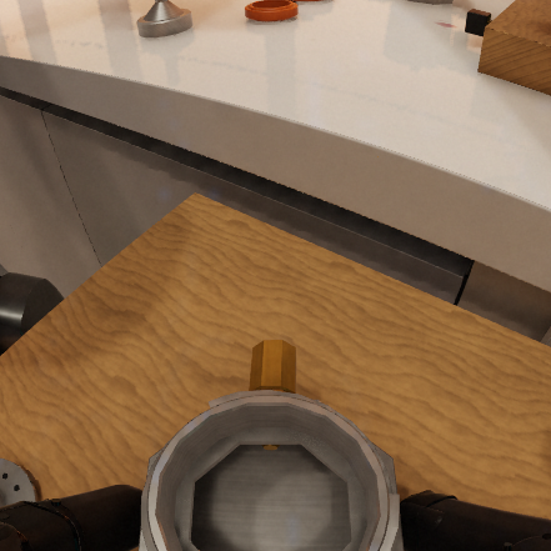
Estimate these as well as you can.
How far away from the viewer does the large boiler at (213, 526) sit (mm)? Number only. 131
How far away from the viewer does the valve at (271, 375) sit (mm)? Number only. 130
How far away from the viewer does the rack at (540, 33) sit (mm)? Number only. 208
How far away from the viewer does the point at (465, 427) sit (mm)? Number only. 153
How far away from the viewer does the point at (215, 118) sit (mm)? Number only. 218
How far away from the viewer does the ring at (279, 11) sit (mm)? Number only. 298
